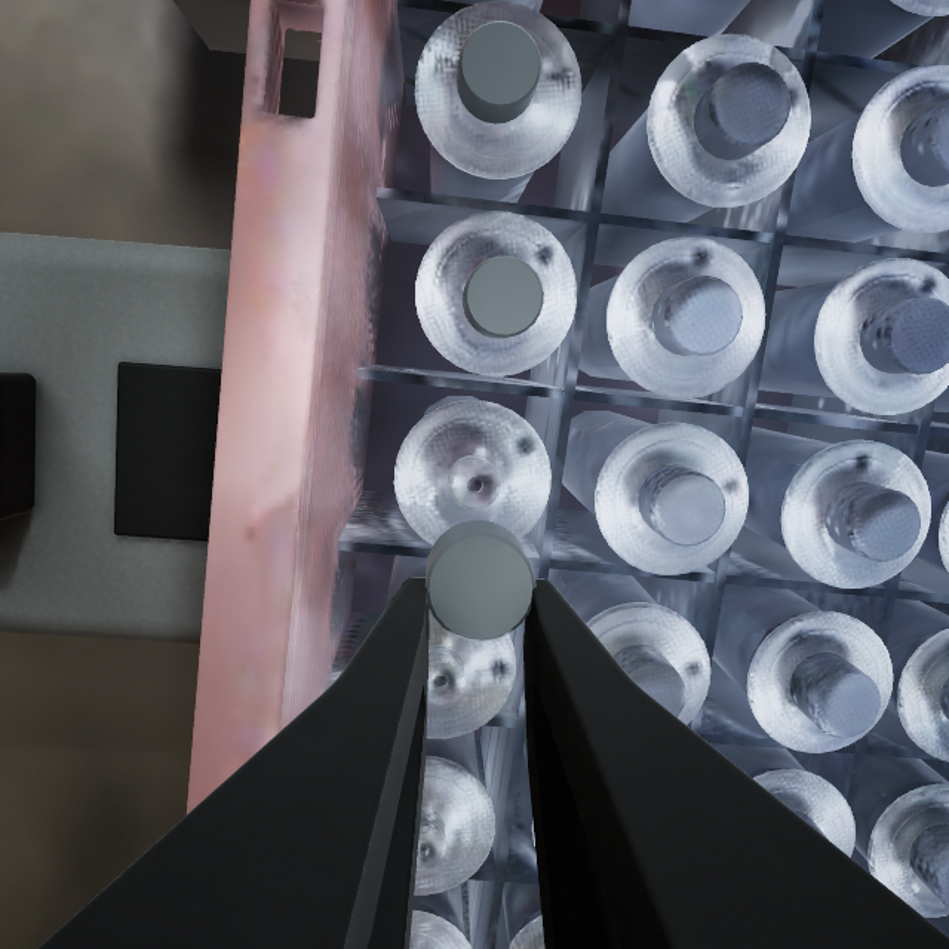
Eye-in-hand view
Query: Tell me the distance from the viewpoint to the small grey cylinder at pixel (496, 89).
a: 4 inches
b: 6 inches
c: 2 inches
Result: b
